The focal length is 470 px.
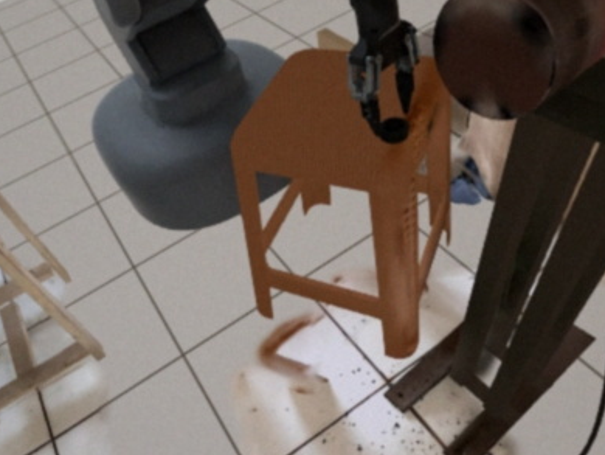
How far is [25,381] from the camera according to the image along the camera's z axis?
38.39 inches

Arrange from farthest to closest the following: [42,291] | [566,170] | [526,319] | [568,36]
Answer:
[42,291], [526,319], [566,170], [568,36]

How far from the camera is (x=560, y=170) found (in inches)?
22.80

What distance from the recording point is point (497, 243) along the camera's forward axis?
1.926 feet

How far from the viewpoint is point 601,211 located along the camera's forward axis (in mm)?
449

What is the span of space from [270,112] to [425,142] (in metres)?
0.243

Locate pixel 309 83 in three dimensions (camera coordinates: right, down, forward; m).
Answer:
(0.010, -0.237, 0.800)

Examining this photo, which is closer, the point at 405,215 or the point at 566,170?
the point at 566,170

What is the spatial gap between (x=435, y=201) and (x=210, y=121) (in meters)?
0.551

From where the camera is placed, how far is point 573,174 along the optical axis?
0.575 metres

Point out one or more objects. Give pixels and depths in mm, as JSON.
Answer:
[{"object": "dark red cylinder", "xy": [494, 33], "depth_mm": 269}]

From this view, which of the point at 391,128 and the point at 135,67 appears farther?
the point at 135,67

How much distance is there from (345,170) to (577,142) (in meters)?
0.275

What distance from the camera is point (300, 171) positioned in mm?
706

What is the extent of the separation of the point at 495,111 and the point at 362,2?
30.9cm

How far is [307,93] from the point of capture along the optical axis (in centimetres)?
78.0

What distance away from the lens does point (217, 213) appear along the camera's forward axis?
1.148m

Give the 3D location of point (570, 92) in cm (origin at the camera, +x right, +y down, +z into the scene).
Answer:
(21.6, -10.8, 40.4)
